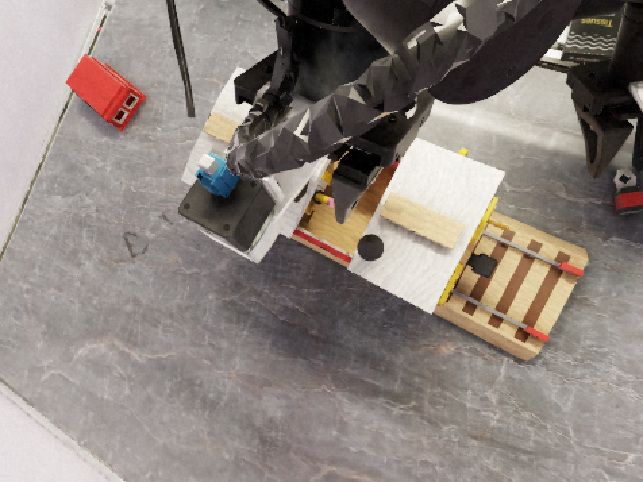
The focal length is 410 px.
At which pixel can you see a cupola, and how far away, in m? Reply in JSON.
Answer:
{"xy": [112, 93], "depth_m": 0.595}

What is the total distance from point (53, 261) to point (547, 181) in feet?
2.333

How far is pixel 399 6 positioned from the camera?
121 mm

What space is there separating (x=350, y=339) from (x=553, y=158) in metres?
0.310

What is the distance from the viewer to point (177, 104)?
2.033ft

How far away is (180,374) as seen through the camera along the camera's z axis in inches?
22.27

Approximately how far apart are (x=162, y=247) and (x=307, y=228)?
0.264 meters

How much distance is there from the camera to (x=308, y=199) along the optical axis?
0.353m

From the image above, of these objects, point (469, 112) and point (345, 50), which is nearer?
point (345, 50)

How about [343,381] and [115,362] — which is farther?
[115,362]

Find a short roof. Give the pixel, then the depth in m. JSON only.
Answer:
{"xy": [419, 200], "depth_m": 0.323}

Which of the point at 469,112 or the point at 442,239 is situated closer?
the point at 442,239

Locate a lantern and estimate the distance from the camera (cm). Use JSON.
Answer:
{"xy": [623, 196], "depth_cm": 43.0}

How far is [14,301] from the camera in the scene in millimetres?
666

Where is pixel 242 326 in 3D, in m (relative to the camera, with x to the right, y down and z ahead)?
(-0.105, 0.113, 0.548)

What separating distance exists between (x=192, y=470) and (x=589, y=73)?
2.053ft

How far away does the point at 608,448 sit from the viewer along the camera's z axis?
0.424 meters

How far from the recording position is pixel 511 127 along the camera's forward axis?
0.484 metres

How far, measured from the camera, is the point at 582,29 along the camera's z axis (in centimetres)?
46.1

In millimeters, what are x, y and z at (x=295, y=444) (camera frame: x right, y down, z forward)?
(-33, 252, 511)
